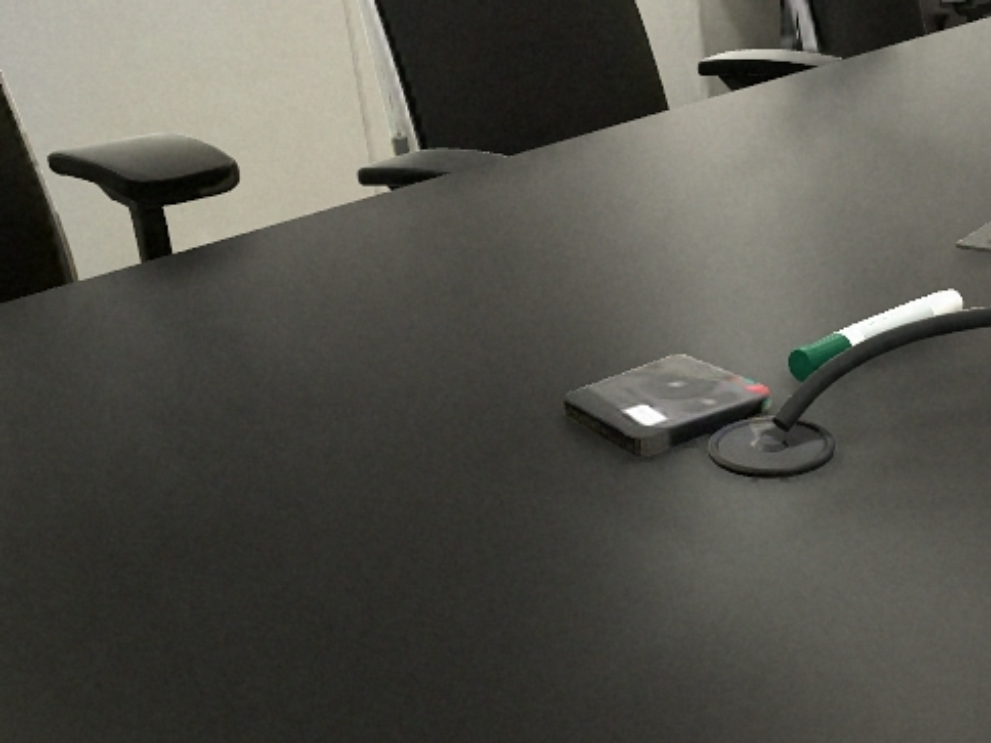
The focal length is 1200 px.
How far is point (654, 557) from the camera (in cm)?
49.6
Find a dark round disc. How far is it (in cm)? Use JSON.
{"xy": [799, 451], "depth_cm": 57.0}
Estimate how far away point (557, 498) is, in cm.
54.8
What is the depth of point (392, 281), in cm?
86.3
